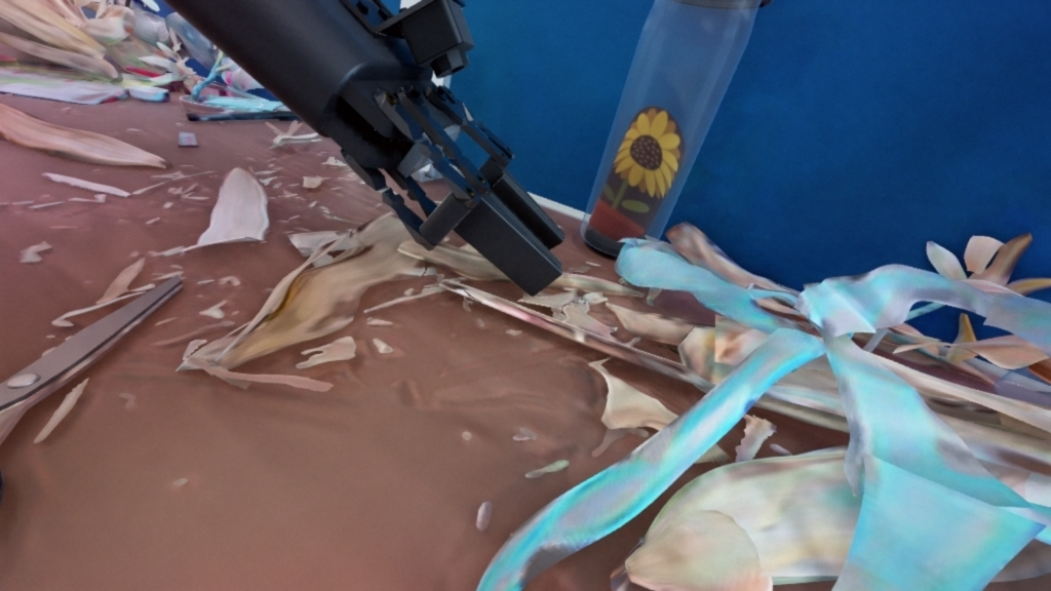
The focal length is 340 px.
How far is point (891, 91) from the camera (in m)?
0.208
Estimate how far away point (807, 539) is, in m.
0.091
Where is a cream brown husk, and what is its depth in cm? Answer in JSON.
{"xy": [292, 320], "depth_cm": 14.1}
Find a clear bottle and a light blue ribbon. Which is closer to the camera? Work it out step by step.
Clear bottle: at (713, 39), depth ~ 18.1 cm
Light blue ribbon: at (957, 546), depth ~ 7.7 cm
Comparison: 7.7 < 18.1
Answer: light blue ribbon
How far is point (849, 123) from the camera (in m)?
0.222
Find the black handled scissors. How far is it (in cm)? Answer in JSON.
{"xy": [16, 403], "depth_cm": 9.7}
